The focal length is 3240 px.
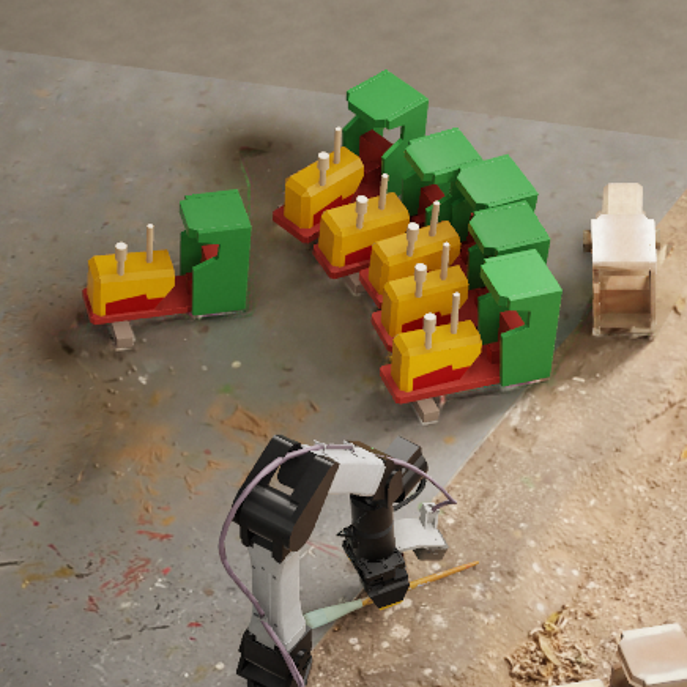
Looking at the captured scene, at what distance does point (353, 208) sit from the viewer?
16.120 feet

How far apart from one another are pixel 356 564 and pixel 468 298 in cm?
63.4

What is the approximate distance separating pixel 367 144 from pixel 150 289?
1.486ft

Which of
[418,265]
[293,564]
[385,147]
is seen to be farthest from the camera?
[385,147]

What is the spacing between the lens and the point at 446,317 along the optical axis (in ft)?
15.868

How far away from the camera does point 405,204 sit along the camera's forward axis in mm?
4996

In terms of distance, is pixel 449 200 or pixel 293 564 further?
pixel 449 200

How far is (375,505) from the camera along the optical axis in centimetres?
432.5

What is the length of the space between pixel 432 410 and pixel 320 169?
0.450 metres

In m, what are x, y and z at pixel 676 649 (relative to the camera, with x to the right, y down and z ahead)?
(0.441, 0.406, 4.288)

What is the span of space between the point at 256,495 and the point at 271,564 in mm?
100

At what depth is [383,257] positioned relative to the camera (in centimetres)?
483.6

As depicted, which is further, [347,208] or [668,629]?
[347,208]

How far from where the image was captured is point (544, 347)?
4745 mm

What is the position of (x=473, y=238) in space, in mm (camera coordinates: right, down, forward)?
(199, -160, 4958)

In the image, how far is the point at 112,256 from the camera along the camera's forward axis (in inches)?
191.21

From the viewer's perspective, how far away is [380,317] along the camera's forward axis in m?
4.852

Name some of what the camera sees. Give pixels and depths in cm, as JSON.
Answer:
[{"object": "painted toy vehicle", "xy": [123, 300], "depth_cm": 485.6}]
